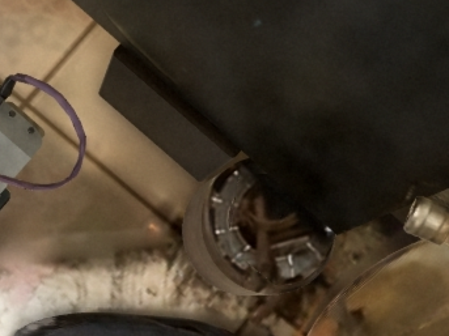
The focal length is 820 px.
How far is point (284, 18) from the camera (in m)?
0.511
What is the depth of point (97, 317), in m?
0.760
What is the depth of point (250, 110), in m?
0.622
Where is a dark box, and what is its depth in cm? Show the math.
Position in the image: (125, 76)
Opposite edges: (107, 67), (220, 167)
Size in pixels = √((220 − 107)² + (167 − 67)²) = 151 px
Actual size ≈ 13.2 cm
Distance from the camera = focal length × actual size ÷ size in pixels = 820 × 13.2 ÷ 151 = 71.7 cm
